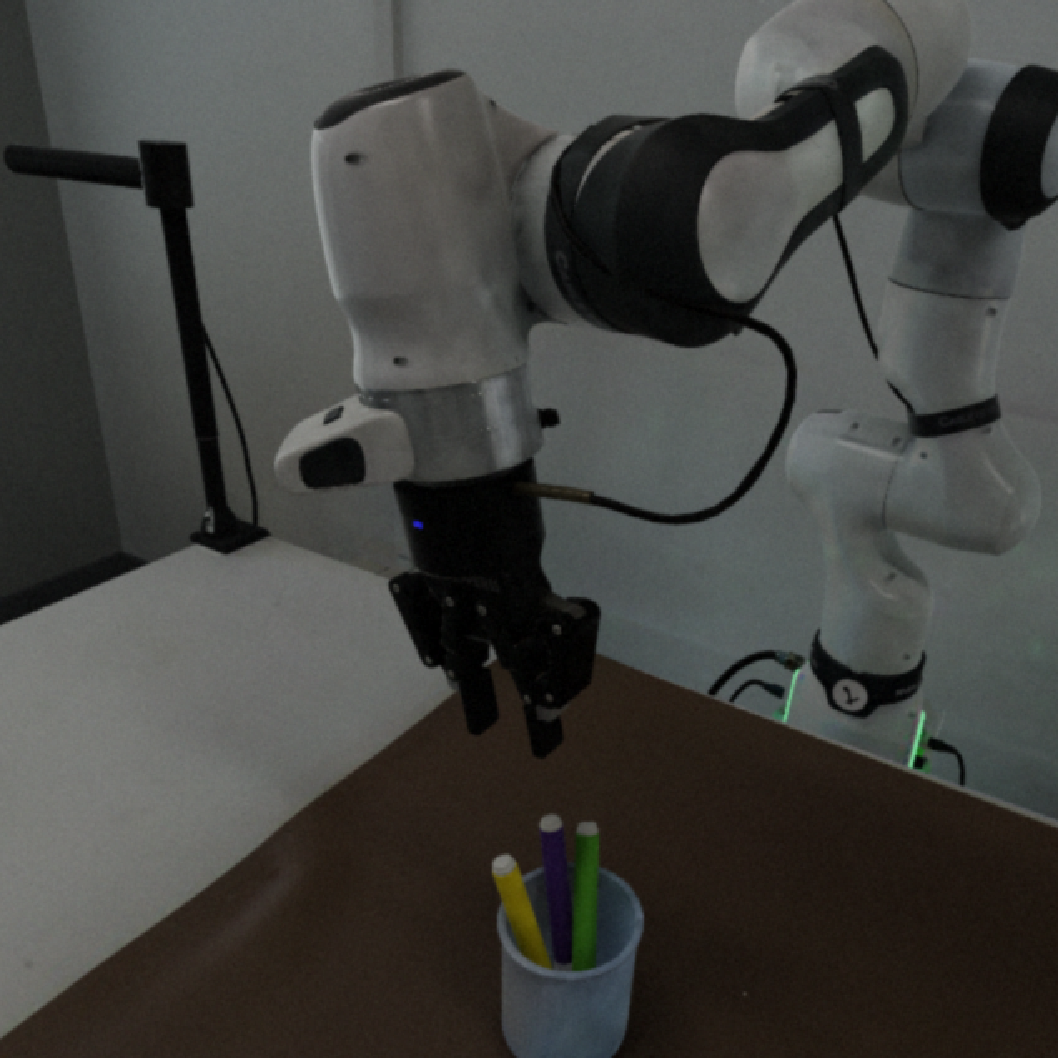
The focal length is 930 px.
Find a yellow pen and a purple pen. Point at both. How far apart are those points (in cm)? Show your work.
Yellow pen: pixel (534, 950), depth ≈ 58.5 cm
Purple pen: pixel (564, 930), depth ≈ 61.1 cm
Difference in the image plane ≈ 1.7 cm
Depth difference = 61.1 - 58.5 = 2.6 cm
Distance = √(difference in the image plane² + depth difference²) = √(1.7² + 2.6²) = 3.1 cm
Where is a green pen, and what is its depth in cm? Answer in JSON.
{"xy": [583, 882], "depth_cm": 60.7}
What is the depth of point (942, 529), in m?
0.870
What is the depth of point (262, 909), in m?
0.689
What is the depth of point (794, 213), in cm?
44.8
